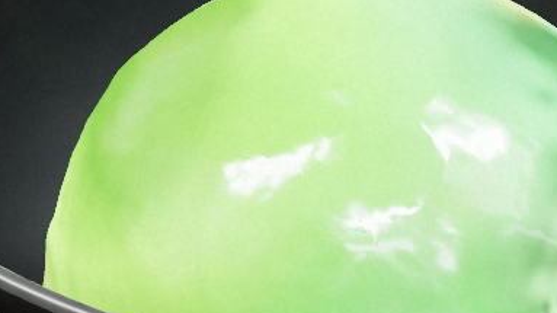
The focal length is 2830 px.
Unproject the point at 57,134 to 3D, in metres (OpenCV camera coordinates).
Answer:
(-0.034, -0.003, 0.432)

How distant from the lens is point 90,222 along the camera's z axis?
0.33 m

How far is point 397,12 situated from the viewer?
1.079ft

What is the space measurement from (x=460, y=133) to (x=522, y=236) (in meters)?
0.01

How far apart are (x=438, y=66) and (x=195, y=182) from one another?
0.100 feet

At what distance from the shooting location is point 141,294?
319mm

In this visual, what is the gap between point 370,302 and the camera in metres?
0.31

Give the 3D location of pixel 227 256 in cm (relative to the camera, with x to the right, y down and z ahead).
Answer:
(-0.6, 1.1, 31.3)

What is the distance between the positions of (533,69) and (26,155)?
12.1 centimetres

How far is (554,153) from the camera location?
1.051 ft

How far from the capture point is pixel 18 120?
1.402 ft

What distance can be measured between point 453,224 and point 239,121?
27 millimetres

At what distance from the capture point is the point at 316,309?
0.31 meters

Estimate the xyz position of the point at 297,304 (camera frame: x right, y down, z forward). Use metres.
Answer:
(0.002, 0.016, 0.310)

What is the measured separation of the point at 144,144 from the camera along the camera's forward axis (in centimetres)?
32.5

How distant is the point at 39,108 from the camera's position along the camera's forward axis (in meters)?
0.43
